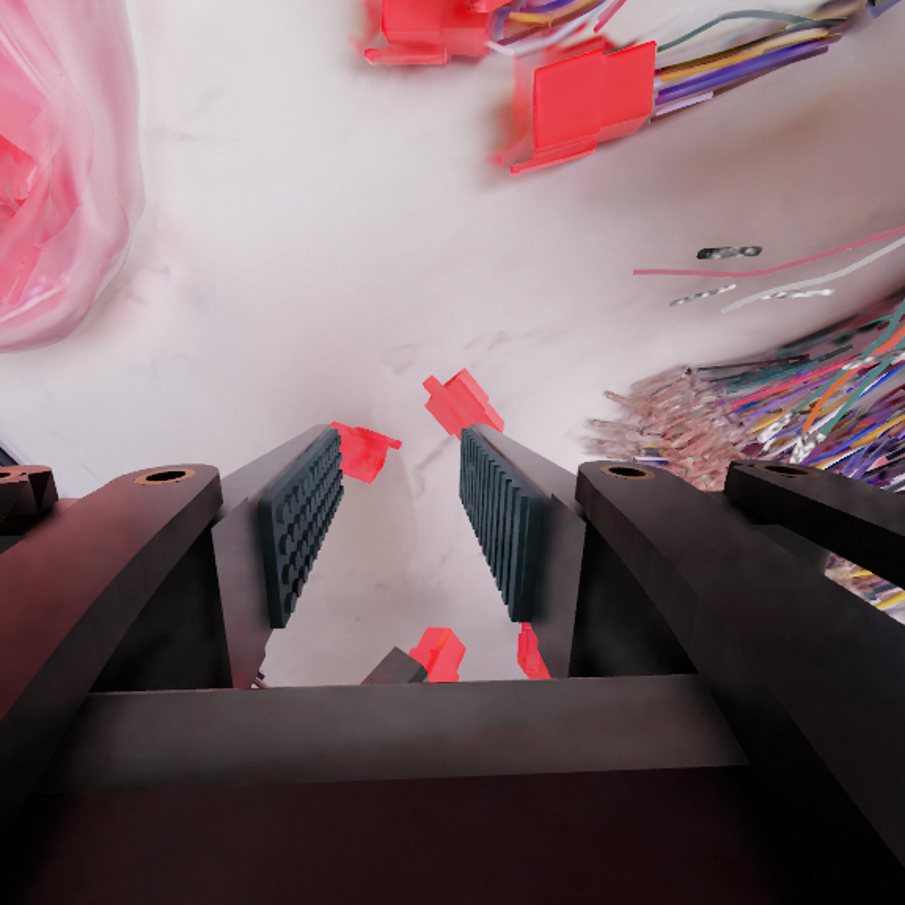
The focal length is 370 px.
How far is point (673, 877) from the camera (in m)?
0.013
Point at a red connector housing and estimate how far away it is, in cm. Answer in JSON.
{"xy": [580, 104], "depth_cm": 9.8}
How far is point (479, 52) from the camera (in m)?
0.109
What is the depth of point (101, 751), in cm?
1.9
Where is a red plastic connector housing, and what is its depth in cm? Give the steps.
Location: (454, 401)
Edges: (441, 424), (483, 390)
Size in the image = √((483 − 441)² + (424 − 390)²) = 54 px
Real size ≈ 2.2 cm
Depth = focal length × real size ÷ size in the image = 370 × 2.2 ÷ 54 = 15.1 cm
